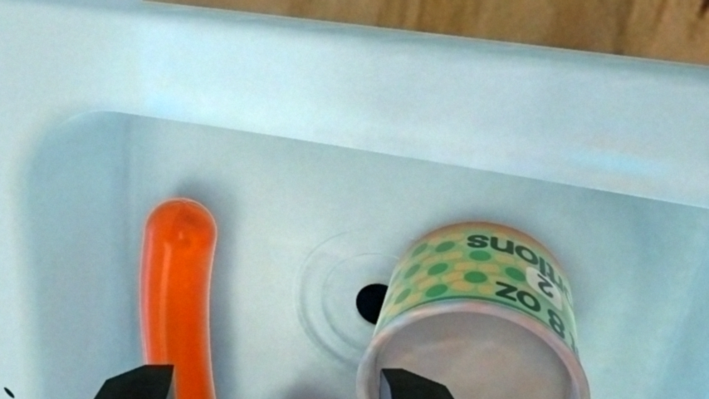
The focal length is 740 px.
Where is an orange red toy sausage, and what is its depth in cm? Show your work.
Location: (187, 244)
Edges: (141, 326), (209, 325)
Span in the image = sqrt((209 - 141)^2 + (326 - 325)^2) = 68 px
Physical span ≈ 2.5 cm
Depth = focal length * physical span / span in the image = 740 * 2.5 / 68 = 27.2 cm
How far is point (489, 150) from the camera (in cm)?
17.8
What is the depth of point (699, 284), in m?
0.229
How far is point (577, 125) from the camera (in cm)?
17.0
